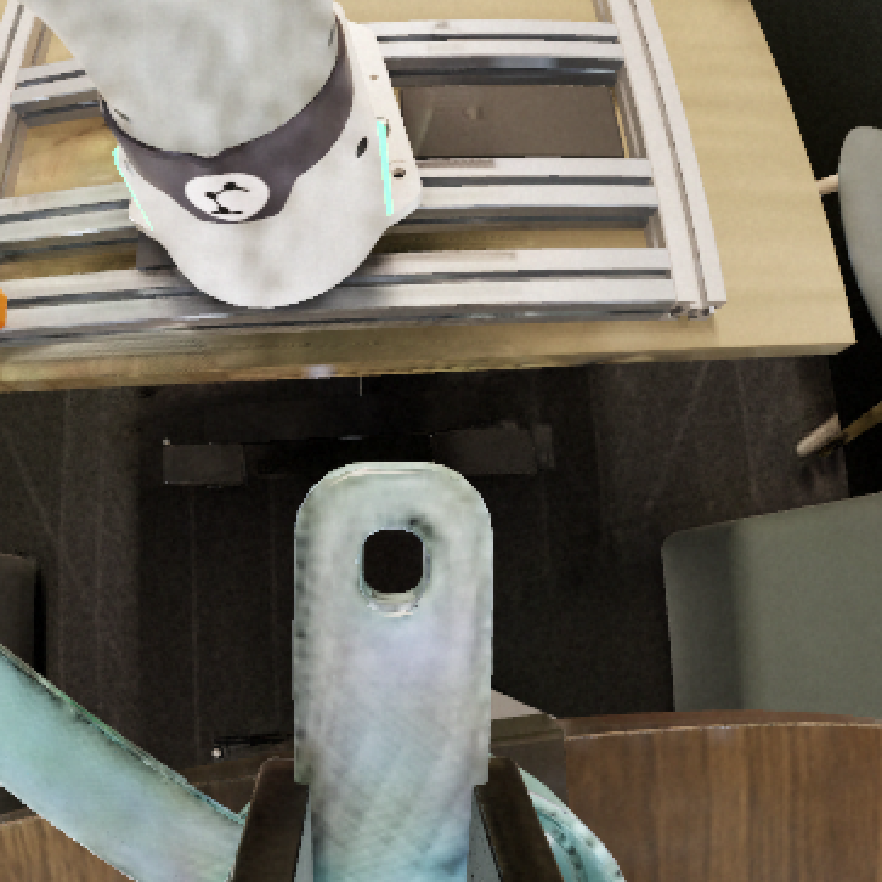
Which side of the fingers is the medium teal measuring cup @ column 81, row 786 on, and how far over?
left: 0.053 metres
How far is the medium teal measuring cup @ column 81, row 786 from where the picture was taken?
0.104 metres
